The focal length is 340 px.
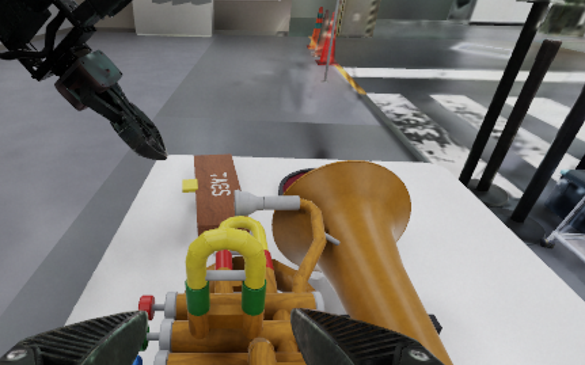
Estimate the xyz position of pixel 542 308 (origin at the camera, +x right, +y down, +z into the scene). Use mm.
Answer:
(278, 151, 462)

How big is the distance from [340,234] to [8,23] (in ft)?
1.52

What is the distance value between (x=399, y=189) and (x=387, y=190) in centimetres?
1.8

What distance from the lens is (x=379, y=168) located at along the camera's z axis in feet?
1.26

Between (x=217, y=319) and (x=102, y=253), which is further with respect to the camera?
(x=102, y=253)

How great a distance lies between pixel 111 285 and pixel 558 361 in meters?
0.49

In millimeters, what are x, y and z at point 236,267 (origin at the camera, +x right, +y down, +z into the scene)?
(-57, 82, 309)

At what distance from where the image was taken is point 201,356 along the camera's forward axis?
0.19 metres

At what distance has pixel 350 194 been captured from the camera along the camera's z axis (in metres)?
0.37

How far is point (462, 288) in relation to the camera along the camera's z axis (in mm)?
473

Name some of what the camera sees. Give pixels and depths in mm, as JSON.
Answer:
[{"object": "yellow u-shaped tube", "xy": [201, 254], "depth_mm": 172}]

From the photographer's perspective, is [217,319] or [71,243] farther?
[71,243]

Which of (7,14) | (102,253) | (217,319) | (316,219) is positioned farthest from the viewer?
(102,253)

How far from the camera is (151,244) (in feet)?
1.50

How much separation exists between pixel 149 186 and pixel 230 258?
0.39 metres

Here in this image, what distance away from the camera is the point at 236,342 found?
210 mm

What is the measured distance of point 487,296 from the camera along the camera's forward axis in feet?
1.53

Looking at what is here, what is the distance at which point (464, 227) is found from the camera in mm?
596
